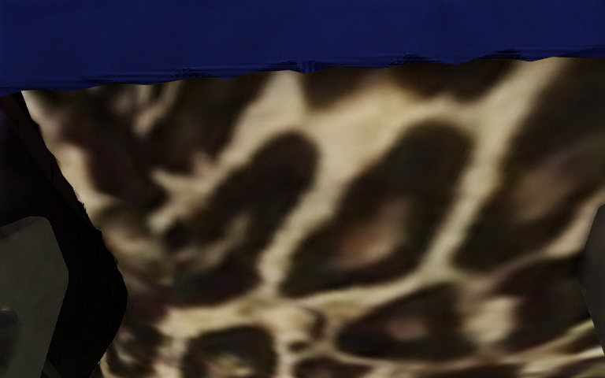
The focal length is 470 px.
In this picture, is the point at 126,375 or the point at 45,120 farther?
the point at 126,375

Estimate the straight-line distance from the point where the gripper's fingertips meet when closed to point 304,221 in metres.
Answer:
0.005

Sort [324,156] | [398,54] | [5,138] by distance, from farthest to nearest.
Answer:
[5,138], [324,156], [398,54]

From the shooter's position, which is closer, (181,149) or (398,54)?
(398,54)

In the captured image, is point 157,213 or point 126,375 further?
point 126,375

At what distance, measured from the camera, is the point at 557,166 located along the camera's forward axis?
7.0 cm

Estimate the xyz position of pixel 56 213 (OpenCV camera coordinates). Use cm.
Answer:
(-5.3, 0.5, 10.2)

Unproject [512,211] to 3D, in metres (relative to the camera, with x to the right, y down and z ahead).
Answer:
(0.032, 0.003, 0.072)

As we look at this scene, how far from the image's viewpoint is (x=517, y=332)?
0.287 feet

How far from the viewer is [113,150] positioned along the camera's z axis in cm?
8.0

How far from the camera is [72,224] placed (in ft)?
0.347

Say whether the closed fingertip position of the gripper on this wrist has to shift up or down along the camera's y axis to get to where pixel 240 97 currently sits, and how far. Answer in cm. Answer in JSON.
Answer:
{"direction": "up", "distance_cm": 2.3}

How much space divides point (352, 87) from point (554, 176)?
33 mm

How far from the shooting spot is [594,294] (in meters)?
0.076

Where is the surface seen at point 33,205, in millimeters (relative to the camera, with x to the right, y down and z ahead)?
(-56, 3, 98)

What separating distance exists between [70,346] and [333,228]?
0.091 m

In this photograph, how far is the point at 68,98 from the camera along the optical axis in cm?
7.8

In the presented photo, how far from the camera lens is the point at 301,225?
7.7cm

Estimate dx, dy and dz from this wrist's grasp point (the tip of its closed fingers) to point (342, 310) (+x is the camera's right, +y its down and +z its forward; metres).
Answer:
(0.004, 0.013, 0.004)

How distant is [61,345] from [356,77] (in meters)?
0.106

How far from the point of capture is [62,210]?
103 mm

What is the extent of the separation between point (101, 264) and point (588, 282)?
10.4 centimetres

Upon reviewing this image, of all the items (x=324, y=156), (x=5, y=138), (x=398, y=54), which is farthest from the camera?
(x=5, y=138)

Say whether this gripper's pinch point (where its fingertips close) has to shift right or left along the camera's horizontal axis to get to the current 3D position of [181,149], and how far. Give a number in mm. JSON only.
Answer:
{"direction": "left", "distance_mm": 23}

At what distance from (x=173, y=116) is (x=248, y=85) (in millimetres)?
14

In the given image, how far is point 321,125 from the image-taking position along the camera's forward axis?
0.233 feet
